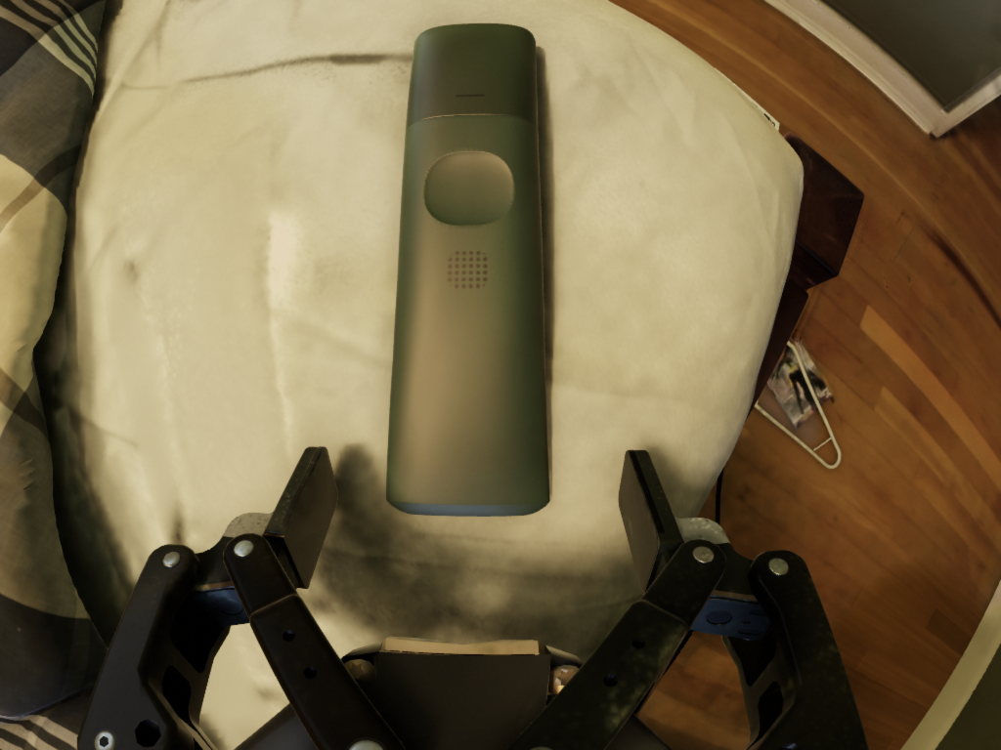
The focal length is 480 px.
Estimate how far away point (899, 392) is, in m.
0.790
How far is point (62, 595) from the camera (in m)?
0.111
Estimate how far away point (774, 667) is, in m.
0.073
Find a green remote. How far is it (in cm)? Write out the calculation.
Position in the image: (455, 352)
Opposite edges: (398, 270), (542, 270)
Size in pixels = 542 - 398 = 144 px
Actual size: about 4.5 cm
Depth = focal length * actual size / size in pixels = 480 * 4.5 / 144 = 15.0 cm
